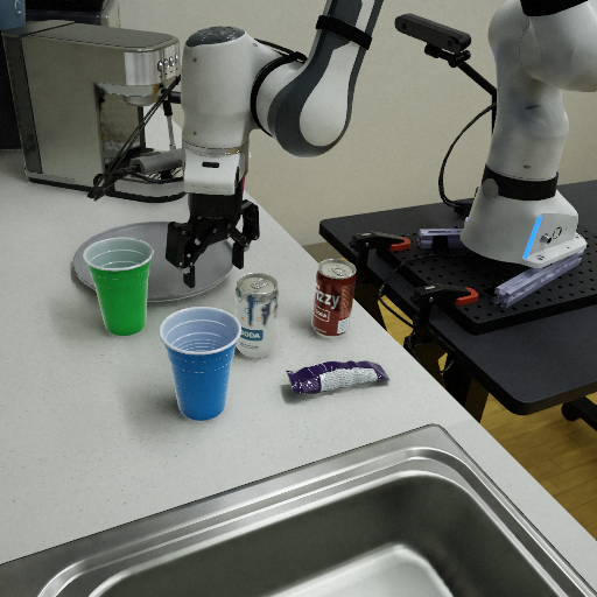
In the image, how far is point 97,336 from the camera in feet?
2.813

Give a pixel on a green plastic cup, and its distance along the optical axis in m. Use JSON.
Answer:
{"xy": [117, 303], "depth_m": 0.824}

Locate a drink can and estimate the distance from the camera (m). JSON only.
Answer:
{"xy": [329, 287], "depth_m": 0.840}

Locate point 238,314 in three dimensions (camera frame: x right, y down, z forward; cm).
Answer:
(-7.9, 2.1, 80.8)

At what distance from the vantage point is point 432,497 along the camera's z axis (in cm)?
69.7

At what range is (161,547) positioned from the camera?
1.935ft

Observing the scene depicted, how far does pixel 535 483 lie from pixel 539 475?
129.5 centimetres

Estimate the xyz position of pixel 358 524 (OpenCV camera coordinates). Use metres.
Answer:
(0.067, 0.252, 0.688)

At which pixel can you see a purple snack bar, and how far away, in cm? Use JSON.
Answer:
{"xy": [359, 376], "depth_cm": 79.1}

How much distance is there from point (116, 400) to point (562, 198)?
779 mm

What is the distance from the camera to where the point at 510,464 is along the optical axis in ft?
2.312

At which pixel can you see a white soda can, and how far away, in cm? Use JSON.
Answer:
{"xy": [257, 337], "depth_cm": 81.5}

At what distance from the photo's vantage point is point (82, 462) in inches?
26.20

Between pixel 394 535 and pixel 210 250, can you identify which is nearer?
pixel 394 535

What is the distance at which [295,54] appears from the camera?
0.764 metres

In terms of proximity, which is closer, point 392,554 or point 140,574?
point 140,574

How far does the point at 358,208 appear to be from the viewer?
2835 millimetres

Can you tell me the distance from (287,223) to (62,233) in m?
1.652

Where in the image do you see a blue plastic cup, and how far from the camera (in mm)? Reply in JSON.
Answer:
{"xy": [204, 364], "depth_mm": 671}

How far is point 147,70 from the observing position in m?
1.125

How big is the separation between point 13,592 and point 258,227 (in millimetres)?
565

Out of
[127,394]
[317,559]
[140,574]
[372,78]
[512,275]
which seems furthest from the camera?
[372,78]
